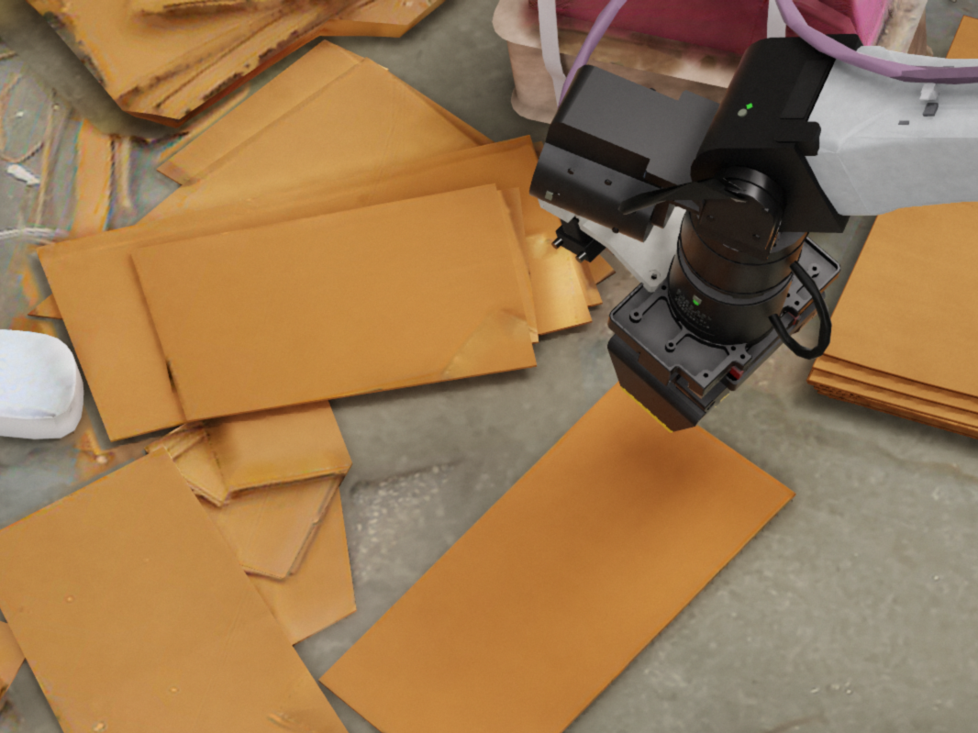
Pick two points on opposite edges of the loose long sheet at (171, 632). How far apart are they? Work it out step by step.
Physical size ≈ 12.1 cm
Opposite edges: (45, 697), (255, 589)
Size in pixels = √((255 - 45)² + (697 - 589)²) = 236 px
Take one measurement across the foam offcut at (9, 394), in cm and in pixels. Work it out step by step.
Physical size ≈ 6.0 cm
Opposite edges: (6, 436), (16, 330)
Size in pixels = √((16 - 6)² + (436 - 330)²) = 106 px
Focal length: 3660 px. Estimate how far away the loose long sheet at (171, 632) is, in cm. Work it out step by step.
Distance = focal length · physical size / size in pixels = 3660 · 12.1 / 236 = 187.7 cm
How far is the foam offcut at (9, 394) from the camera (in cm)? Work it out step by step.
Distance = focal length · physical size / size in pixels = 3660 · 6.0 / 106 = 207.2 cm
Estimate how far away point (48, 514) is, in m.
1.950
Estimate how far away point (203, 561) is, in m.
1.920
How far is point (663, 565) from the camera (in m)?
1.886
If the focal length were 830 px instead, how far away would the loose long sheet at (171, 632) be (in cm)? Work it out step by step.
Distance = focal length · physical size / size in pixels = 830 · 12.1 / 236 = 42.6 cm
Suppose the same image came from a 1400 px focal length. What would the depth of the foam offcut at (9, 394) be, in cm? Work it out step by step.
Distance = focal length · physical size / size in pixels = 1400 · 6.0 / 106 = 79.2 cm
